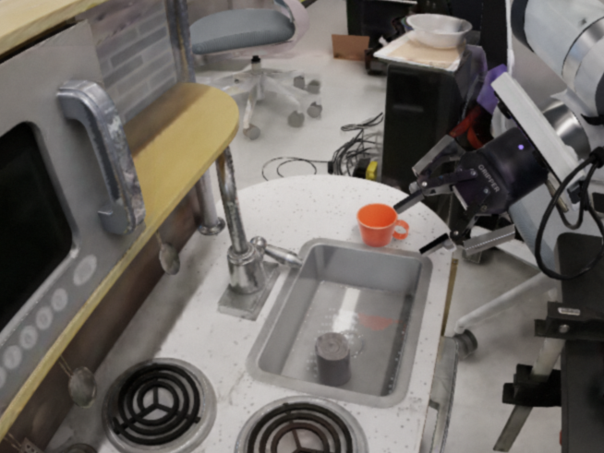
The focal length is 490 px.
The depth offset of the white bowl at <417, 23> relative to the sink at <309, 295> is 79.4 centimetres.
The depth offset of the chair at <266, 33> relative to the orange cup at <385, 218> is 121.8 centimetres.
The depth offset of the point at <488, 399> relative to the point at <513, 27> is 58.7 centimetres.
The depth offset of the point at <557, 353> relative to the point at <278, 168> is -155.1 centimetres.
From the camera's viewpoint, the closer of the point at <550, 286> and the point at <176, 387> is the point at <176, 387>.
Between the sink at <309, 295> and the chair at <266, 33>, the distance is 152.3 centimetres.
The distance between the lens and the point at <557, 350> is 36.3 centimetres.
